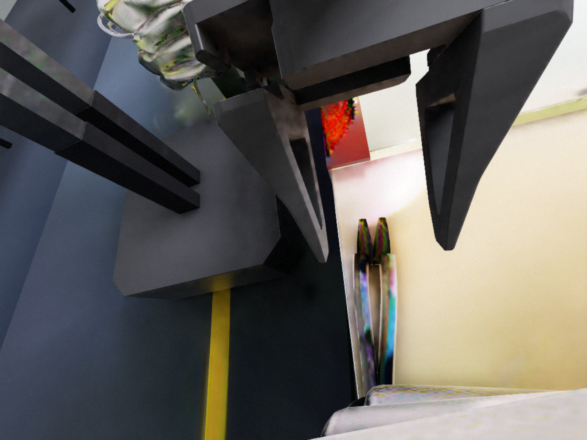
What's the camera depth reading for the spot at (494, 82)? Answer: 6.4 centimeters
If you measured from the camera, would the spot at (153, 405) or the spot at (122, 332) be closer? Answer: the spot at (153, 405)
camera to the spot at (69, 103) distance pls Answer: 51.1 centimeters
Say whether the spot at (64, 240) sits closer to the lens than the spot at (359, 59) does. Answer yes or no. Answer: no
If I'm looking through this camera, how far away is the spot at (89, 167)? Answer: 55.2 centimeters
The spot at (64, 240) from the spot at (153, 405), distance? Answer: 107.9 centimeters
Distance of the spot at (122, 332) relative to the spot at (494, 82)? Answer: 133.0 centimeters
Work out how far the spot at (89, 167) is from the spot at (359, 59). Answer: 68.3 centimeters
